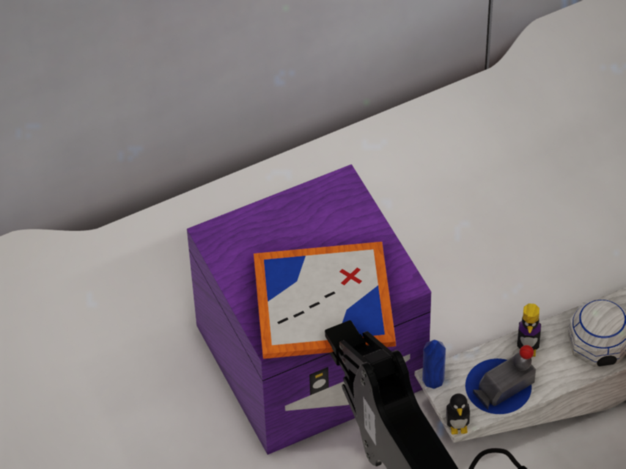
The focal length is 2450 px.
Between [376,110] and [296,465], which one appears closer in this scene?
[296,465]

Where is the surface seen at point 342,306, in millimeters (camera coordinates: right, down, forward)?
(18, 44, 1484)

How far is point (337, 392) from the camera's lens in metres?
1.55

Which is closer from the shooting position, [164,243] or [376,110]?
[164,243]

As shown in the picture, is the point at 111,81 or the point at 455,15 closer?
the point at 111,81

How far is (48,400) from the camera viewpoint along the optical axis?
1.60 metres

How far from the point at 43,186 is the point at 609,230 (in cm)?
38.8

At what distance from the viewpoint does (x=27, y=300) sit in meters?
1.65

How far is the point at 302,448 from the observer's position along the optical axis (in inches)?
62.06

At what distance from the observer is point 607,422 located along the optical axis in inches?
62.35

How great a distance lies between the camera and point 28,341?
1629 mm

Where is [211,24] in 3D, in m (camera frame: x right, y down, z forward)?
(-0.068, -0.140, 1.630)

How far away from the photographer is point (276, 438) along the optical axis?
1562 mm

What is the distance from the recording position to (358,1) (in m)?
1.68

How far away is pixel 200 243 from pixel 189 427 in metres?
0.13

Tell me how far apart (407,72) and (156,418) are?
0.34 meters

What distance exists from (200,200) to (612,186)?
0.937ft
